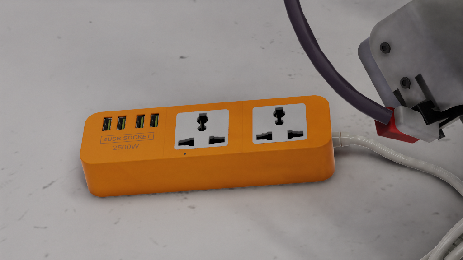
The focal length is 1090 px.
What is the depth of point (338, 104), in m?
0.753
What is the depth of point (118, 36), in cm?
83.8
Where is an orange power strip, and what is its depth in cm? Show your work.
Pixel: (236, 144)
Edges: (79, 156), (349, 135)
Size in the image = sqrt((349 - 79)^2 + (156 - 135)^2) = 271 px
Physical size: about 17.4 cm
Distance = focal length * physical size / size in the image = 1090 * 17.4 / 271 = 70.0 cm
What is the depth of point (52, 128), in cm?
77.0
